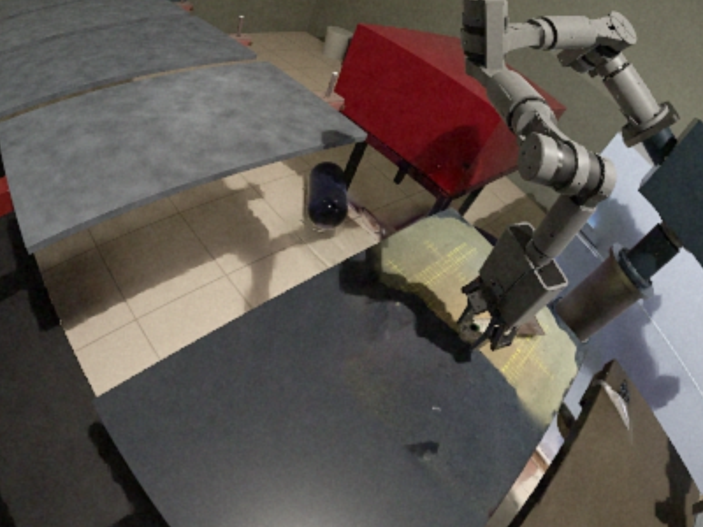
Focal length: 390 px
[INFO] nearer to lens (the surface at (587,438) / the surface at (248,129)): the surface at (587,438)
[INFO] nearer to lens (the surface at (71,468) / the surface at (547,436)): the surface at (71,468)
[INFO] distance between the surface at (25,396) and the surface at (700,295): 82.1 inches
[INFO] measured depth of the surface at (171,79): 33.8 inches
